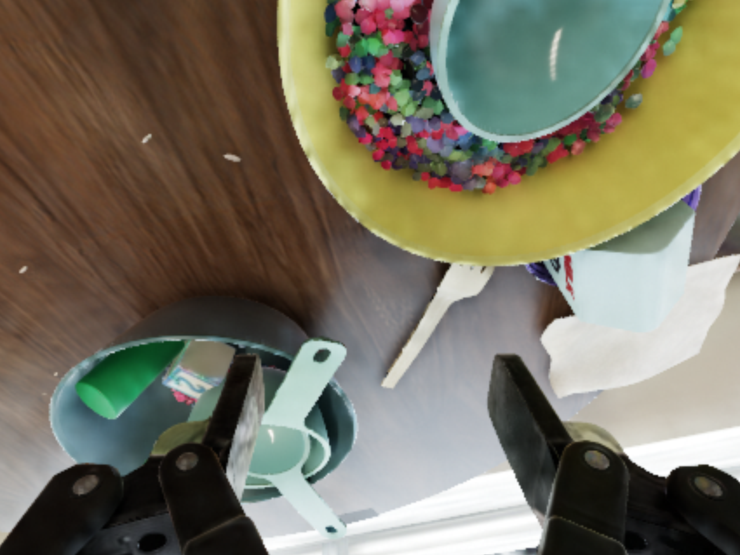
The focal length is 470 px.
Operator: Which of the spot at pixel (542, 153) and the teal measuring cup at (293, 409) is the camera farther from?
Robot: teal measuring cup at (293, 409)
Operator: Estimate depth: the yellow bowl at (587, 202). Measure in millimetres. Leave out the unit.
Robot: 211
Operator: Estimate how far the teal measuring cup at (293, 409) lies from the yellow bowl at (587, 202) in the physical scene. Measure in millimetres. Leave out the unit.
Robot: 177
